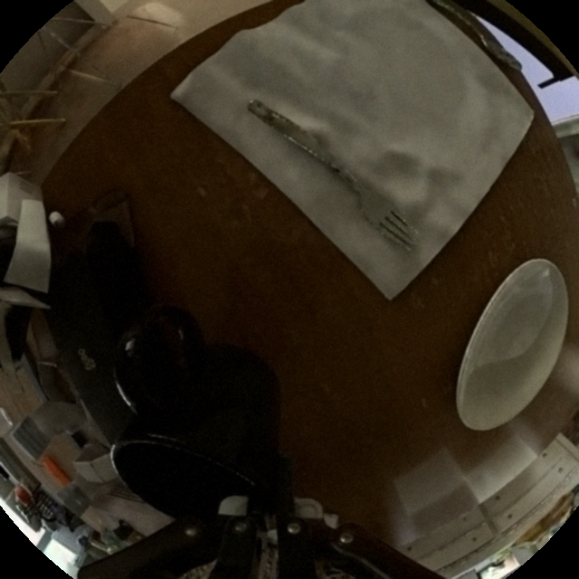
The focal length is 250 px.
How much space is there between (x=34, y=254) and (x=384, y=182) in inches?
10.90

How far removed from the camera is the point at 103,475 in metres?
0.158

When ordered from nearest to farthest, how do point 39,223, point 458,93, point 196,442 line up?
1. point 196,442
2. point 39,223
3. point 458,93

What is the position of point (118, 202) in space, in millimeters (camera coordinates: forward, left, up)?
(187, 162, 83)

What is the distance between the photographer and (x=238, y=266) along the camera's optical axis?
0.663ft

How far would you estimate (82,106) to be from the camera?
2.562ft

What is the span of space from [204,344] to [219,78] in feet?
0.729

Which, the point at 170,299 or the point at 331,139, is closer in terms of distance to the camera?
the point at 331,139

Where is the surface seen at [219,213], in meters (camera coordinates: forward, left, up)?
(0.193, 0.058, 0.062)

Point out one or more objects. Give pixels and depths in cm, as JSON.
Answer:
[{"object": "silver fork", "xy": [373, 212], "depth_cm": 18.9}, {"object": "black mug", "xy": [231, 439], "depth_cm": 8.4}, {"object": "white cloth", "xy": [340, 82], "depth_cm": 16.2}, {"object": "white plate", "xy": [526, 332], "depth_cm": 20.8}]

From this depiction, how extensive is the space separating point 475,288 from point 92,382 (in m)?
0.367

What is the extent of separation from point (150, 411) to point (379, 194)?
0.209 metres

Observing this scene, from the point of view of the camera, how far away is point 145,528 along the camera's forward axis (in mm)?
182

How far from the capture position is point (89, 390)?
6.04 inches

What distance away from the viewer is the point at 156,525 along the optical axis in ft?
0.604

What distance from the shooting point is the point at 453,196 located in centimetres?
18.2

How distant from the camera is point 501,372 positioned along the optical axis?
218mm
